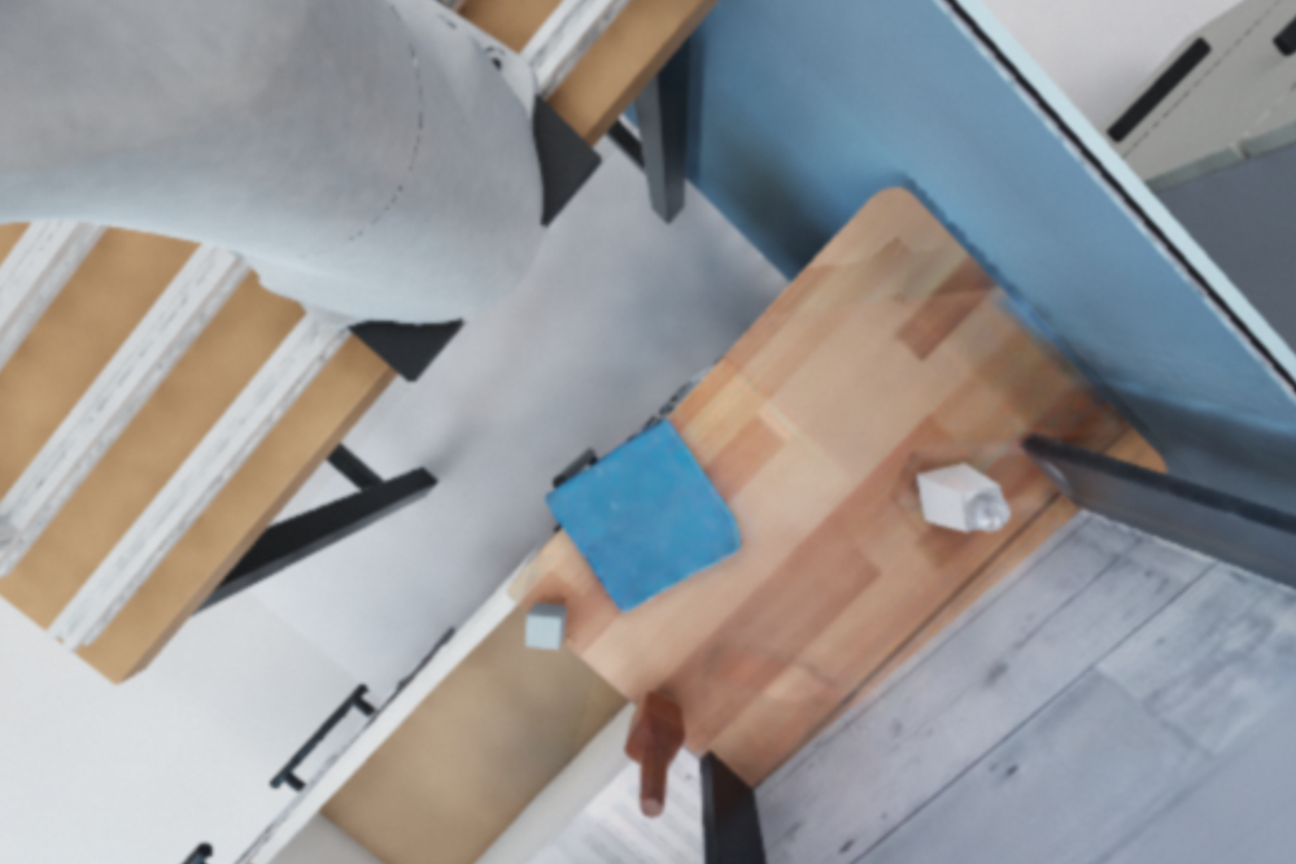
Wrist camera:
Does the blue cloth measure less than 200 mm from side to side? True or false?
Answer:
True.
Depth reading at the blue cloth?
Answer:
452 mm.
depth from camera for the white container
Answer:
394 mm.
